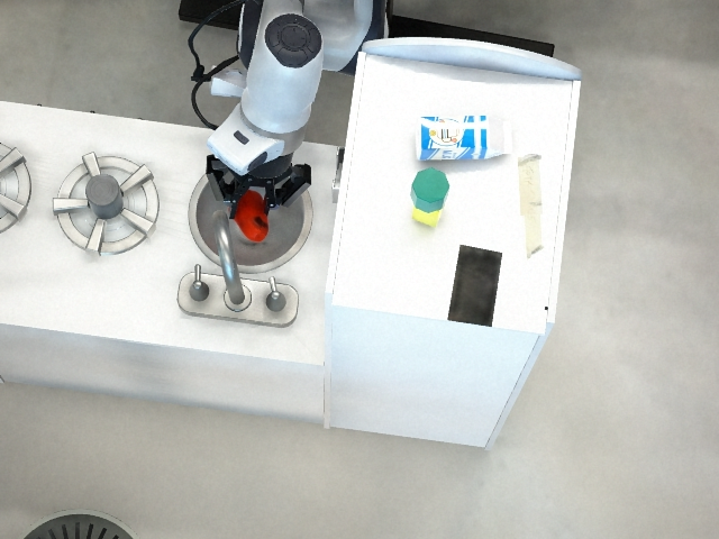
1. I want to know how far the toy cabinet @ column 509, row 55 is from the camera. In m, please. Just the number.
2.14
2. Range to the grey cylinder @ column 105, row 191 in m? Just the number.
2.47
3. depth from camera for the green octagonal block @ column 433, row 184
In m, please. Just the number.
2.05
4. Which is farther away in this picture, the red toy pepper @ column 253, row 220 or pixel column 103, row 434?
pixel column 103, row 434
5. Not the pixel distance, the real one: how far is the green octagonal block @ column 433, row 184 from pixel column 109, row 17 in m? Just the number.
1.18
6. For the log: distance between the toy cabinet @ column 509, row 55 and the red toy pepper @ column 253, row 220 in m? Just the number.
0.51
